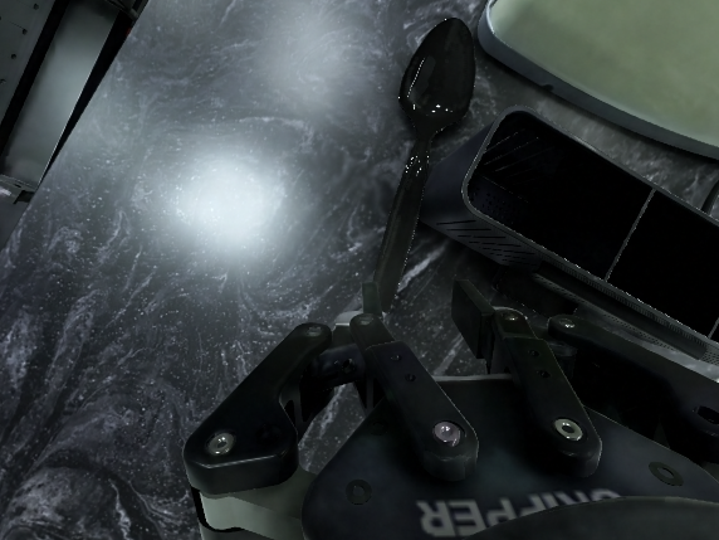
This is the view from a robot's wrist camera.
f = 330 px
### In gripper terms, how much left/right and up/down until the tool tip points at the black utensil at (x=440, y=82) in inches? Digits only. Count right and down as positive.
1.6, -4.8

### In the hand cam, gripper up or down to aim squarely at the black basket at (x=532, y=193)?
up

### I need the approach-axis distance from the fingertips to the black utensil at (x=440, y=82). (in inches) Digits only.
5.3

